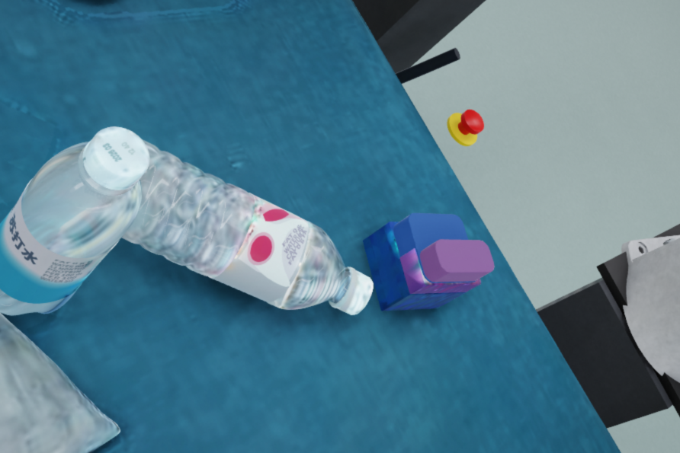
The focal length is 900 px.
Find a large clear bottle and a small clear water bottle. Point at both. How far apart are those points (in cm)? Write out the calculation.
Large clear bottle: pixel (277, 263), depth: about 60.9 cm
Small clear water bottle: pixel (63, 224), depth: about 44.9 cm
Offset in the image plane: about 9.9 cm
Depth offset = 60.9 - 44.9 = 16.0 cm
Total distance = sqrt(offset in the image plane^2 + depth offset^2) = sqrt(9.9^2 + 16.0^2) = 18.8 cm
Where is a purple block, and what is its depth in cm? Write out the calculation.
Position in the image: (453, 256)
Opposite edges: (402, 267), (493, 264)
Span in the image = sqrt((493 - 402)^2 + (267 - 264)^2) = 91 px
Real span: about 7.2 cm
Depth = focal length * real span / span in the image = 900 * 7.2 / 91 = 71.2 cm
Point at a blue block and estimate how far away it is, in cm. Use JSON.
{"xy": [390, 243], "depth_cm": 71.6}
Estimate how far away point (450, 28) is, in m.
1.13
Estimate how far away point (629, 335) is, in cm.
90.0
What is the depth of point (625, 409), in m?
0.92
